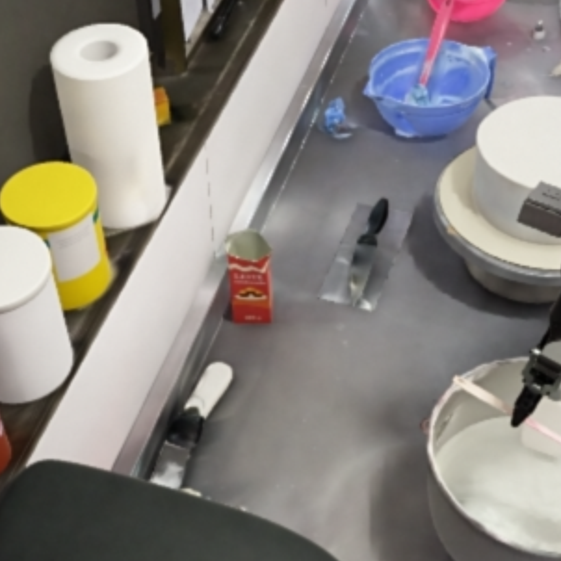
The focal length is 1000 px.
> Judge whether the cake turntable @ (x=530, y=288) lies more than 2 feet away from the camera.
Yes.
> Judge whether the white handled palette knife @ (x=216, y=381) lies more than 3 feet away from the camera.
Yes.
> Judge whether the paper towel roll @ (x=123, y=142) lies more than 2 feet away from the camera.
Yes.
> Judge whether pixel (x=498, y=125) lies more than 1.9 feet away from the camera.
Yes.
> Judge whether the blue mixing bowl @ (x=392, y=73) lies more than 3 feet away from the camera.
Yes.
> Judge whether pixel (x=402, y=188) lies more than 4.2 feet away from the camera.
Yes.
